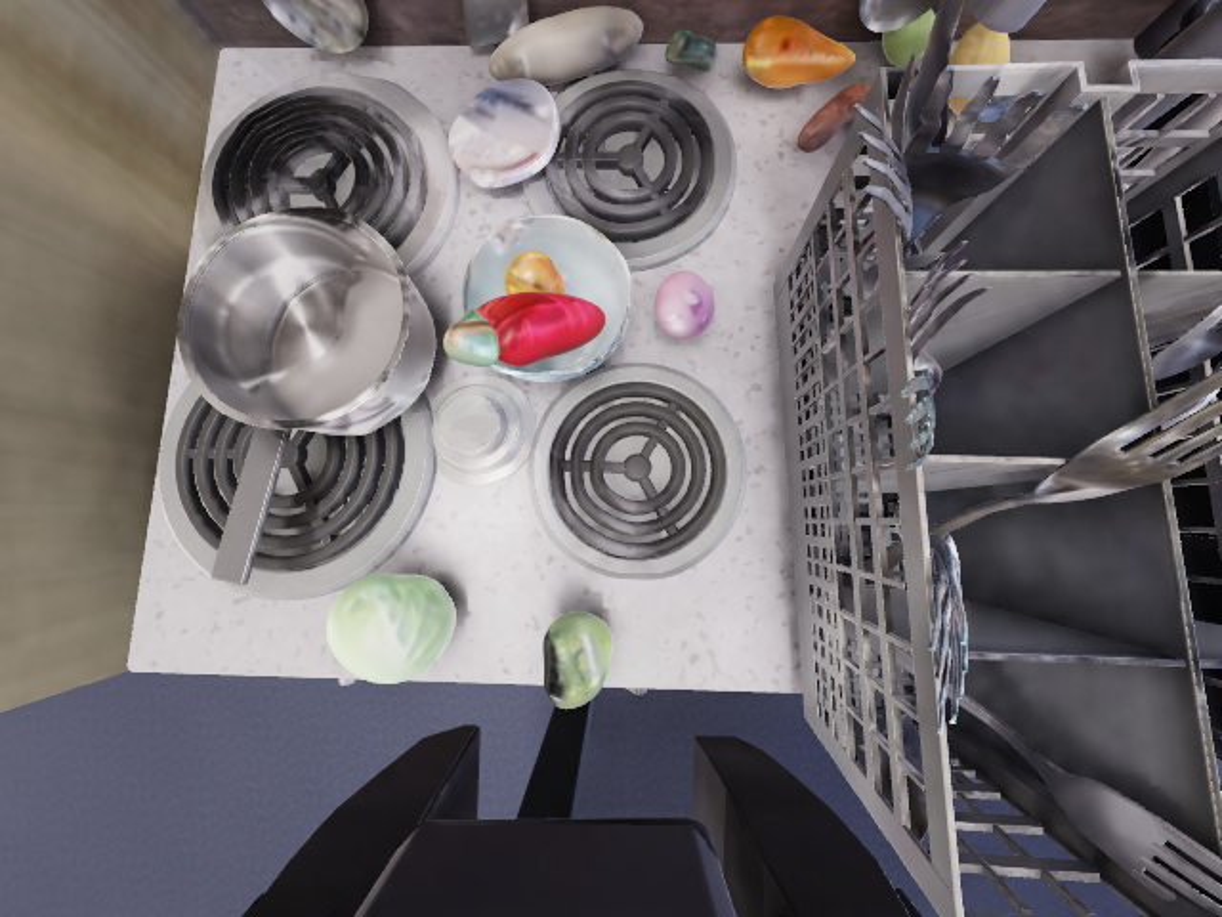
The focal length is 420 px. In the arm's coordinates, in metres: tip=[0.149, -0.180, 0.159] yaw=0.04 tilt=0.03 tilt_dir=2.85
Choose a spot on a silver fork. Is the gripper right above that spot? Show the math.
Silver fork: at (1138, 826)
Spot straight below the gripper: (607, 638)
Gap right in the image ≈ 0.151 m
Gap up in the image ≈ -0.024 m
Image right, in the arm's axes = (cos(yaw), sin(yaw)) = (cos(0.04), sin(0.04)) = (0.999, 0.040)
Image up, in the arm's axes = (-sin(yaw), cos(yaw)) = (-0.040, 0.999)
Move = gap right · image right + gap up · image up = 0.151 · (0.999, 0.040) + (-0.024) · (-0.040, 0.999) = (0.152, -0.018) m
Goal = tip + move = (0.149, -0.180) + (0.152, -0.018) = (0.301, -0.198) m
Distance to move = √(0.152² + (-0.018)²) = 0.153 m
Lined up (within 0.02 m)? 0.153 ≥ 0.02, so no
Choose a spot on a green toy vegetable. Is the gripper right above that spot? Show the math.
Green toy vegetable: at (583, 665)
Spot straight below the gripper: (607, 638)
Gap right in the image ≈ -0.010 m
Gap up in the image ≈ -0.008 m
Image right, in the arm's axes = (cos(yaw), sin(yaw)) = (cos(0.04), sin(0.04)) = (0.999, 0.040)
Image up, in the arm's axes = (-sin(yaw), cos(yaw)) = (-0.040, 0.999)
Move = gap right · image right + gap up · image up = -0.010 · (0.999, 0.040) + (-0.008) · (-0.040, 0.999) = (-0.010, -0.008) m
Goal = tip + move = (0.149, -0.180) + (-0.010, -0.008) = (0.139, -0.188) m
Distance to move = √((-0.010)² + (-0.008)²) = 0.013 m
Lined up (within 0.02 m)? 0.013 < 0.02, so yes
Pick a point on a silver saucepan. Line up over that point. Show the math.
Silver saucepan: at (346, 365)
Spot straight below the gripper: (607, 638)
Gap right in the image ≈ -0.146 m
Gap up in the image ≈ 0.145 m
Image right, in the arm's axes = (cos(yaw), sin(yaw)) = (cos(0.04), sin(0.04)) = (0.999, 0.040)
Image up, in the arm's axes = (-sin(yaw), cos(yaw)) = (-0.040, 0.999)
Move = gap right · image right + gap up · image up = -0.146 · (0.999, 0.040) + 0.145 · (-0.040, 0.999) = (-0.152, 0.139) m
Goal = tip + move = (0.149, -0.180) + (-0.152, 0.139) = (-0.003, -0.041) m
Distance to move = √((-0.152)² + 0.139²) = 0.206 m
Lined up already (within 0.02 m)? 0.206 ≥ 0.02, so no
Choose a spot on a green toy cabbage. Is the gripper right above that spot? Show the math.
Green toy cabbage: at (382, 621)
Spot straight below the gripper: (607, 638)
Gap right in the image ≈ -0.095 m
Gap up in the image ≈ 0.016 m
Image right, in the arm's axes = (cos(yaw), sin(yaw)) = (cos(0.04), sin(0.04)) = (0.999, 0.040)
Image up, in the arm's axes = (-sin(yaw), cos(yaw)) = (-0.040, 0.999)
Move = gap right · image right + gap up · image up = -0.095 · (0.999, 0.040) + 0.016 · (-0.040, 0.999) = (-0.096, 0.012) m
Goal = tip + move = (0.149, -0.180) + (-0.096, 0.012) = (0.053, -0.168) m
Distance to move = √((-0.096)² + 0.012²) = 0.097 m
Lined up (within 0.02 m)? 0.097 ≥ 0.02, so no
